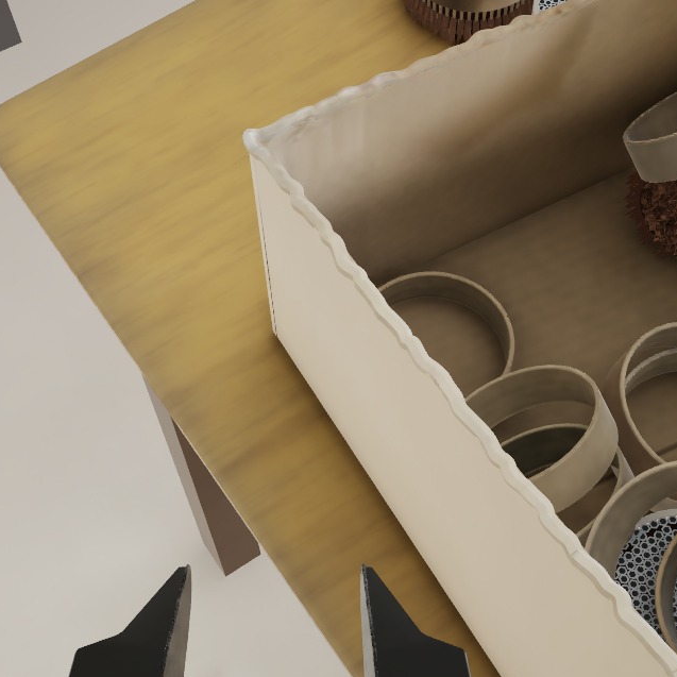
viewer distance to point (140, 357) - 710 mm
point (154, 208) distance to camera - 760 mm
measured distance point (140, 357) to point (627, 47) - 310 mm
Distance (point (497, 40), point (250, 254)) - 219 mm
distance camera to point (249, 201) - 760 mm
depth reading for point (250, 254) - 742 mm
